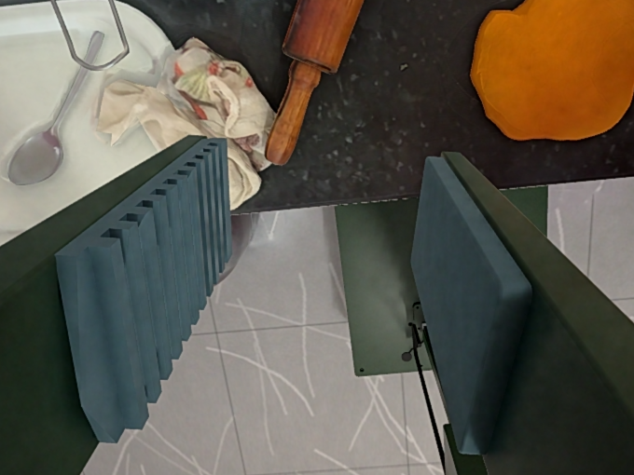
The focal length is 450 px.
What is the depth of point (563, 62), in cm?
42.0
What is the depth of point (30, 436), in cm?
3.8
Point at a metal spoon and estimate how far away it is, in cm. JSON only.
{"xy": [45, 146], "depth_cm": 45.3}
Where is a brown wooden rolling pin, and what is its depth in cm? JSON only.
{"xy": [319, 18], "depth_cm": 37.1}
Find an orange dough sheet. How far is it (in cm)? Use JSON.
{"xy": [520, 67], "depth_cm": 42.2}
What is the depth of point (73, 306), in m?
0.04
